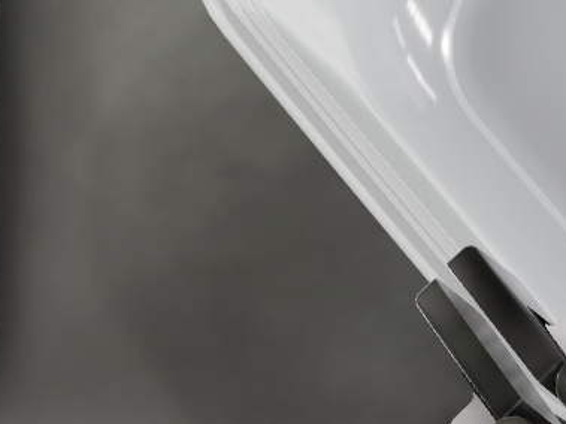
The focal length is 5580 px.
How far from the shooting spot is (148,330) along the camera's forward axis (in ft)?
4.05

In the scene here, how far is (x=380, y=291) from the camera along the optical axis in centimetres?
123.0

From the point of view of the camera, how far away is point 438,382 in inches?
48.21

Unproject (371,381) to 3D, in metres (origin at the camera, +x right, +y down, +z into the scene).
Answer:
(0.019, 0.037, 1.226)

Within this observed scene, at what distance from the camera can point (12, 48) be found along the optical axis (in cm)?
124.9

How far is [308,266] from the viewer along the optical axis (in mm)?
1233

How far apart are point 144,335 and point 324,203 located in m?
0.05

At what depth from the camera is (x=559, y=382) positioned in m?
1.07

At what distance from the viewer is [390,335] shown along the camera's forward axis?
4.028 ft

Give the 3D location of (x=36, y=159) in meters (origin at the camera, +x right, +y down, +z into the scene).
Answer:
(-0.055, -0.012, 1.244)

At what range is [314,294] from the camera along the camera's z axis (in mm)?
1231

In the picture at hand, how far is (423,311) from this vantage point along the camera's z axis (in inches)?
43.35

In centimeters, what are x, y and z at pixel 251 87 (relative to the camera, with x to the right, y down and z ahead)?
(-0.7, -2.8, 124.2)

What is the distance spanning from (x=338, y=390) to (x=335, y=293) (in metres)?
0.02

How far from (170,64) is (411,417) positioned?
0.10m
